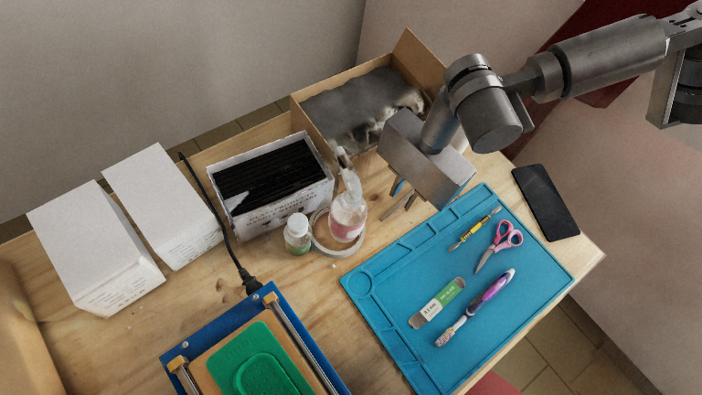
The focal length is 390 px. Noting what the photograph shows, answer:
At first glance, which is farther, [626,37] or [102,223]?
[102,223]

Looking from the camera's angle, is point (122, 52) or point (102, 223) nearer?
point (102, 223)

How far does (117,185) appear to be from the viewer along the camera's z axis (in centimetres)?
58.7

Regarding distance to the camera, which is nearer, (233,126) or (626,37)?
(626,37)

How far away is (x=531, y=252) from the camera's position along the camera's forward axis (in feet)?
2.355

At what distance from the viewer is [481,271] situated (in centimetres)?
69.0

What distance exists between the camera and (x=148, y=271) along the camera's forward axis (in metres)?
0.564

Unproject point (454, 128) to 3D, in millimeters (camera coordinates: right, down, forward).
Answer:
(131, -87, 493)

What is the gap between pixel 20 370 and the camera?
1.558 feet

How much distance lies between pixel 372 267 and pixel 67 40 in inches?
43.07

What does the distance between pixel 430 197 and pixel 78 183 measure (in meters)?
1.506

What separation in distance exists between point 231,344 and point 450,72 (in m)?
0.414

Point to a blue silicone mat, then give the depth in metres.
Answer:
[429,263], 0.686 metres

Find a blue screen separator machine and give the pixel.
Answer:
[271, 301]

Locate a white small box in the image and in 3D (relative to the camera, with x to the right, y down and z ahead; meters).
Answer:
(159, 195), at (-0.288, -0.003, 0.588)

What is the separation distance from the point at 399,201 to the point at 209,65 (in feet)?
3.556

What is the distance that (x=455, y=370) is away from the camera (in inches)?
23.98

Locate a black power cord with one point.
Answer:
[193, 173]

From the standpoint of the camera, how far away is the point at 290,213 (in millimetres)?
665

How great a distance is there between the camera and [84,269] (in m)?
0.530

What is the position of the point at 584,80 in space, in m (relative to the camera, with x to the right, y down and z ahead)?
(0.234, -0.117, 0.391)
